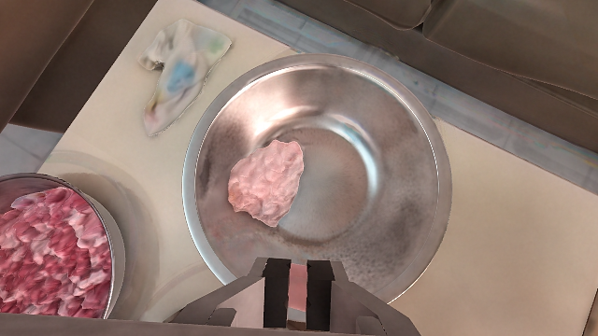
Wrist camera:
distance from camera to the crumpled cloth seen at <204, 47>? Give it in cm.
about 30.7cm
What distance separates pixel <90, 65> from the camera? Give it in cm.
about 65.0cm
Which is closer to the camera if you compare pixel <203, 158> and pixel <267, 140>?
pixel <203, 158>
Is it pixel <157, 141> or pixel <448, 196> that's farther from the camera?
pixel <157, 141>
How far away from the viewer does pixel <345, 226> sit? Give it in cm.
about 27.6cm
How far from the camera would you say pixel <571, 51> is? Give it in cm.
about 41.4cm
